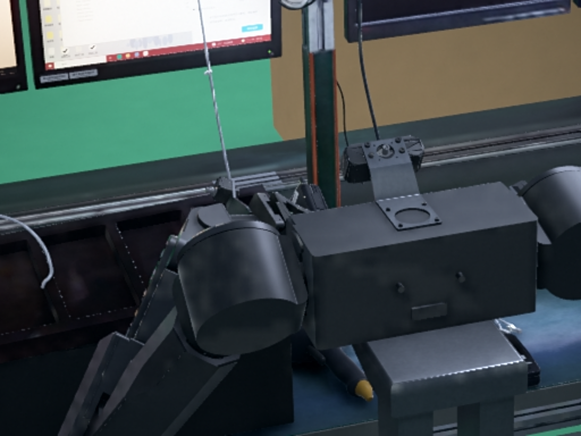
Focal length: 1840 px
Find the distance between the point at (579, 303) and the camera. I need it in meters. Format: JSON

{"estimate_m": 2.98}

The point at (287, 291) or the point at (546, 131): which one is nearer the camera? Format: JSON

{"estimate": "point at (287, 291)"}

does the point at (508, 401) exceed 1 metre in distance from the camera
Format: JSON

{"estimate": true}

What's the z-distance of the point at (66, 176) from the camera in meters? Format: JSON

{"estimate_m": 3.51}

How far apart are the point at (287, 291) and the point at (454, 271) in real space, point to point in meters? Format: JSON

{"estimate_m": 0.19}

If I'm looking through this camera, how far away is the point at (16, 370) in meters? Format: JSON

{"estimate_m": 2.52}

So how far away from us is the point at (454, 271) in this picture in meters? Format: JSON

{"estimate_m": 2.02}

